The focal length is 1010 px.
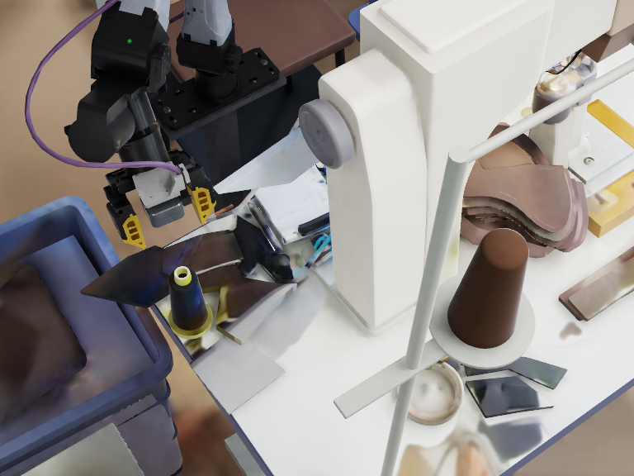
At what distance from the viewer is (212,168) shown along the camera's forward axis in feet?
5.750

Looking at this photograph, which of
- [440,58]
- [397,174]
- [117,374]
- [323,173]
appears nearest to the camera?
[440,58]

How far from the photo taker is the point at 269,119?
2.494 m

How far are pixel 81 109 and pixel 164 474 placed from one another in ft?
3.293

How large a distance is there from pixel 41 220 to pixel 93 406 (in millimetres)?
357

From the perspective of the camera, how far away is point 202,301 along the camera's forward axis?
1332 millimetres

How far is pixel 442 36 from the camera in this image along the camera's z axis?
1.068m

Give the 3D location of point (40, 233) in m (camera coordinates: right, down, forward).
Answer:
(-0.465, -0.008, 1.702)

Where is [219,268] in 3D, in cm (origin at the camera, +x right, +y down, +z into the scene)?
(-13.6, 4.2, 140.2)

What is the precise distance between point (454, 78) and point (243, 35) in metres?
1.028

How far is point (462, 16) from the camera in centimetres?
108.6

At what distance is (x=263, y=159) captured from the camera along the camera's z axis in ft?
3.898

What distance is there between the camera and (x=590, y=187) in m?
1.488

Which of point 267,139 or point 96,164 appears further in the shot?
point 267,139

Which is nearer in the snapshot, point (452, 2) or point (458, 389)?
point (452, 2)

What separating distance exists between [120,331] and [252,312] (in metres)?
0.379

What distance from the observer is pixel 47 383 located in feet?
5.197

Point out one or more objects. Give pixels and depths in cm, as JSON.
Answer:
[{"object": "black thread cone", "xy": [184, 316], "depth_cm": 133.3}, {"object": "flat grey square", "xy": [234, 380], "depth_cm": 133.6}, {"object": "blue basket", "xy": [140, 325], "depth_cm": 159.2}]
